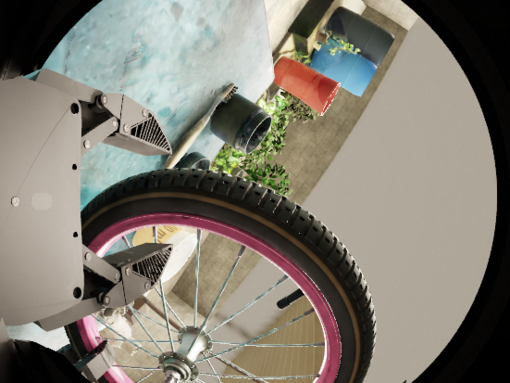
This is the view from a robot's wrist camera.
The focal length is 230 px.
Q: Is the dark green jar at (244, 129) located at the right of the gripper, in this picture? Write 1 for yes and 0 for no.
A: 1
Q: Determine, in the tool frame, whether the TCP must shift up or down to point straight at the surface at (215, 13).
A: Up
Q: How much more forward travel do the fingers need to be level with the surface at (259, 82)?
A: Approximately 25.9 centimetres
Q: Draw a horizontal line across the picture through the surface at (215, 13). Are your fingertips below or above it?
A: Below
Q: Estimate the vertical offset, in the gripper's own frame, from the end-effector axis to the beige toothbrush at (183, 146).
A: Up 7.8 centimetres
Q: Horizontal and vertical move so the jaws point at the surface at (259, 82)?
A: Right 6.5 centimetres / up 23.4 centimetres
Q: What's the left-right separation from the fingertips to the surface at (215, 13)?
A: Right 3.3 centimetres
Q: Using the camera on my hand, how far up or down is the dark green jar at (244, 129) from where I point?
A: Up 10.9 centimetres
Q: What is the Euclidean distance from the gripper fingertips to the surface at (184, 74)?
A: Approximately 16.0 centimetres
